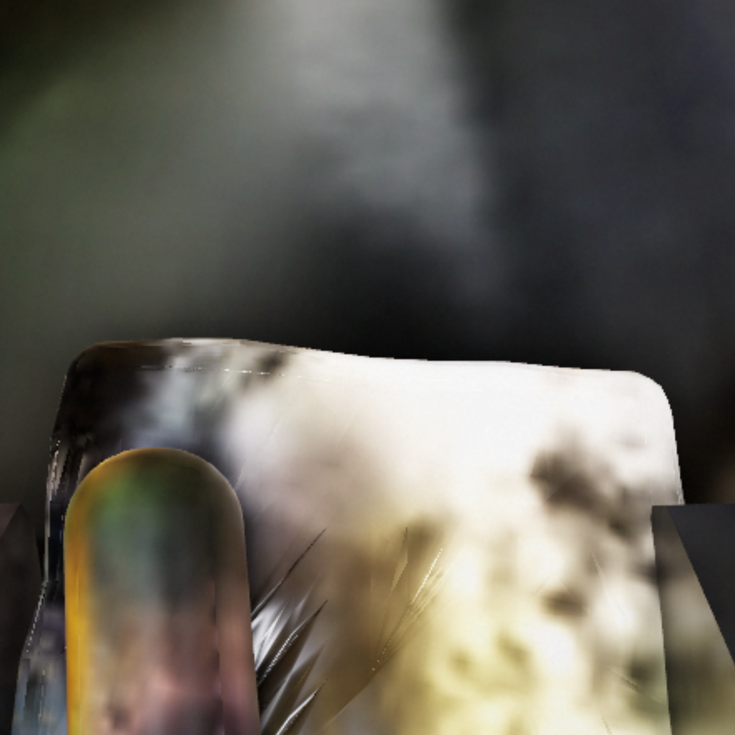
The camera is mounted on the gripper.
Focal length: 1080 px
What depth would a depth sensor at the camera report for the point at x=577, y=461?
roughly 73 millimetres
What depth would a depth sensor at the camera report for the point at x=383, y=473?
roughly 71 millimetres
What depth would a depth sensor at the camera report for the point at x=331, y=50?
roughly 100 millimetres
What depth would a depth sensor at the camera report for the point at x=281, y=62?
roughly 100 millimetres
